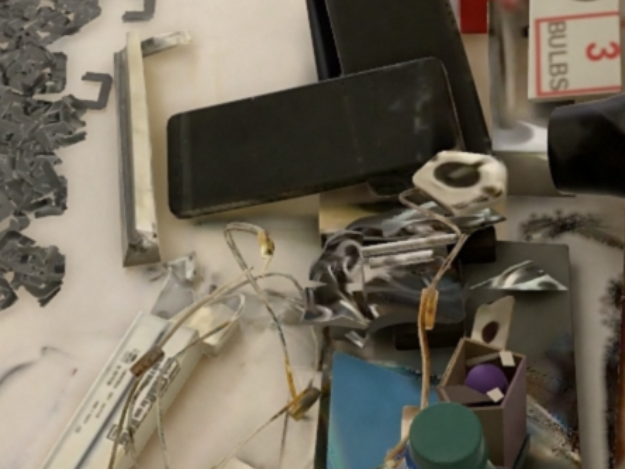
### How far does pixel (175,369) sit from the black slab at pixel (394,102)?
About 0.2m

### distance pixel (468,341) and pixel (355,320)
About 0.1m

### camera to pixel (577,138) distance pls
About 1.5m

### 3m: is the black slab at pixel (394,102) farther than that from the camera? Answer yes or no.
No

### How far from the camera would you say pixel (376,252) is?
About 1.6m

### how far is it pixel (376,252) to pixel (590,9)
About 0.2m

